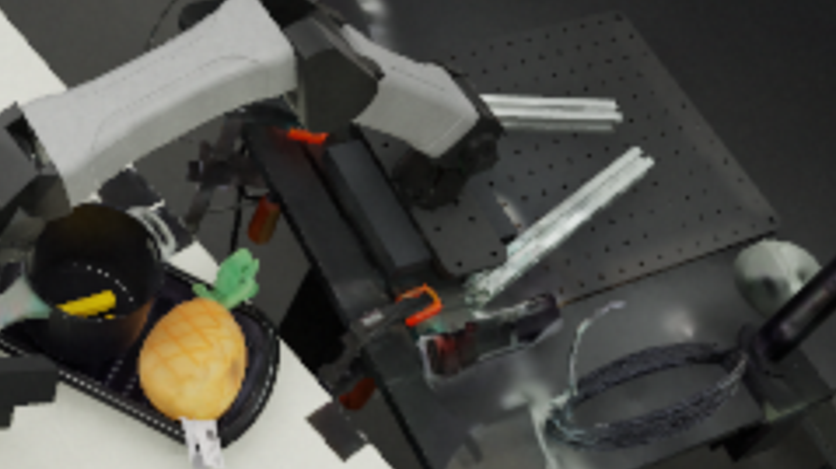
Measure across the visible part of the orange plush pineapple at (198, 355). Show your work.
Real span: about 8.1 cm
Endpoints: (144, 347), (244, 363)
Span in pixels = sqrt((244 - 144)^2 + (363 - 347)^2) = 101 px
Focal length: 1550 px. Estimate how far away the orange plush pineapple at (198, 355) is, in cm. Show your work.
Depth = focal length * real span / span in pixels = 1550 * 8.1 / 101 = 124.3 cm
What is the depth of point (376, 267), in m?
1.419
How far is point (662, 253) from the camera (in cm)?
150.8
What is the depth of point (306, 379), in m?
1.339
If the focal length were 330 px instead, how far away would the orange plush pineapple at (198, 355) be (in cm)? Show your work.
Depth = focal length * real span / span in pixels = 330 * 8.1 / 101 = 26.5 cm
